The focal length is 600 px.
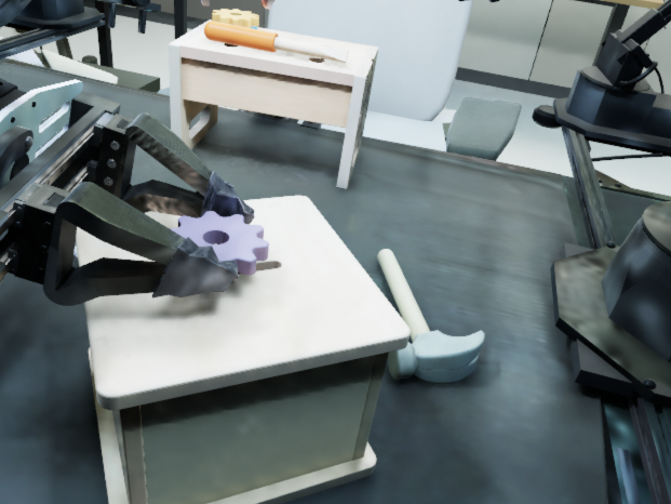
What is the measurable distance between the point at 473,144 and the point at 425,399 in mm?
624

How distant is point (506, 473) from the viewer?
1.215ft

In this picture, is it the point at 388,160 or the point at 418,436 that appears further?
the point at 388,160

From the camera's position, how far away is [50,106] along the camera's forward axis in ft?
0.985

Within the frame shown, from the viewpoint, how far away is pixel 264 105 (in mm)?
632

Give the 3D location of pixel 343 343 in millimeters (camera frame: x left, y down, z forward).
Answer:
(-4, 44, 286)

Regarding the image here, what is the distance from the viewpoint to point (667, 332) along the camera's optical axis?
0.431m

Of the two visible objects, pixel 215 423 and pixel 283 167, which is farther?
pixel 283 167

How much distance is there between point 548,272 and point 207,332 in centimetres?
39.5

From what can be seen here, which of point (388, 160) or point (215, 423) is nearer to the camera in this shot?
point (215, 423)

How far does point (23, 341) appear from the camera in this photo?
412mm

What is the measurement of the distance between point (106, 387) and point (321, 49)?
1.501ft

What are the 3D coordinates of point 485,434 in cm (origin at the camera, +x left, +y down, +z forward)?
(-9.9, 12.0, 39.5)

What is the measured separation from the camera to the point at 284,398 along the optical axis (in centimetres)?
29.6

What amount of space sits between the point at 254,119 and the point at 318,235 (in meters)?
0.482

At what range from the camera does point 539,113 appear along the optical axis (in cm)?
93.5

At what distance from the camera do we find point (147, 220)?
0.853 ft
